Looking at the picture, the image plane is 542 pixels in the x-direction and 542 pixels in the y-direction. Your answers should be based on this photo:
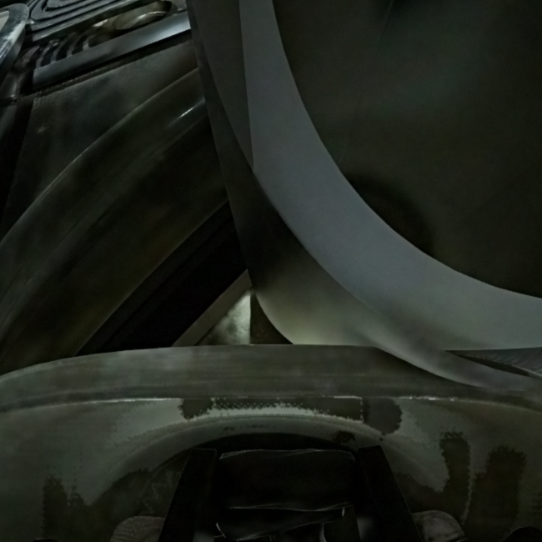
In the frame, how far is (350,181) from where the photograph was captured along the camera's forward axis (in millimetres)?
105

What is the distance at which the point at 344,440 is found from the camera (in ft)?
0.262

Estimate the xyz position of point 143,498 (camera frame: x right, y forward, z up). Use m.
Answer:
(-0.046, 0.077, -0.082)

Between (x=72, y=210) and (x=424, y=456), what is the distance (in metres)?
0.102

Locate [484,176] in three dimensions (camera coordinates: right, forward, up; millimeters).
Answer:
(60, 65, 26)

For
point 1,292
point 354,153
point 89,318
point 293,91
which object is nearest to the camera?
point 293,91

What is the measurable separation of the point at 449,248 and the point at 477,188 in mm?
24

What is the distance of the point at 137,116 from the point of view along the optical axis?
0.054 meters

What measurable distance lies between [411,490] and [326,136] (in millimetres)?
120

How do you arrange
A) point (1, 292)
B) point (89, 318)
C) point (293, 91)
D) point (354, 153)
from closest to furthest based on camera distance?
point (293, 91) → point (1, 292) → point (89, 318) → point (354, 153)

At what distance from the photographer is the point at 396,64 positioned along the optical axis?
0.056 meters

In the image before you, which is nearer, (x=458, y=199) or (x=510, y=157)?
(x=510, y=157)

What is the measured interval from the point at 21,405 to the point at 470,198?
10.7cm

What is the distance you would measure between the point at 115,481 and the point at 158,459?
1.8 centimetres

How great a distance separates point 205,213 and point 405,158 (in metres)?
0.068

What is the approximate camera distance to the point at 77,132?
71mm

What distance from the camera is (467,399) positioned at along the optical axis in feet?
0.072

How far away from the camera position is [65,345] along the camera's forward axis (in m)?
0.067

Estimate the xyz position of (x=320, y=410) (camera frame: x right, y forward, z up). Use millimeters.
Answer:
(9, 52, -27)

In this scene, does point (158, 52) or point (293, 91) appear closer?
point (293, 91)

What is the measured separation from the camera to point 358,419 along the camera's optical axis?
0.055 metres

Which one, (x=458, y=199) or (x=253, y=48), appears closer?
(x=253, y=48)

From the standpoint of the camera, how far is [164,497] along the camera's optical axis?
0.078 m
